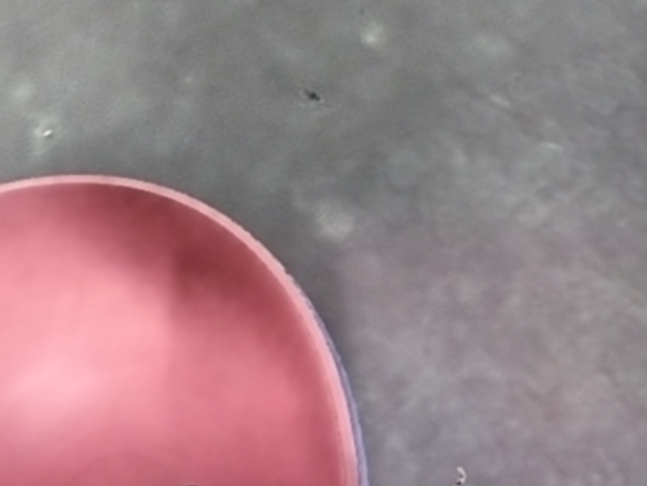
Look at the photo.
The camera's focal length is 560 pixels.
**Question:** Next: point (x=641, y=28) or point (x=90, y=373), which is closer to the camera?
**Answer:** Point (x=90, y=373).

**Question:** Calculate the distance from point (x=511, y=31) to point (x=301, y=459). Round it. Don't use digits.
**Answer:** Eighteen centimetres.

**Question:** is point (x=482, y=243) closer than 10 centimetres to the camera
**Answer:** Nope.

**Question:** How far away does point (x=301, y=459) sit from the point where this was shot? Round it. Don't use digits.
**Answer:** Fifteen centimetres.

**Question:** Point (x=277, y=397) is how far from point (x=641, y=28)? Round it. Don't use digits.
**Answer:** Twenty centimetres.

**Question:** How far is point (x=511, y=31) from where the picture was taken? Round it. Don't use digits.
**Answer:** Twenty-two centimetres.

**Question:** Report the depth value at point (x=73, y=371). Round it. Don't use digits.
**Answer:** Nineteen centimetres.

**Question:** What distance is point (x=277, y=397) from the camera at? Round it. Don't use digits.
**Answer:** Sixteen centimetres.

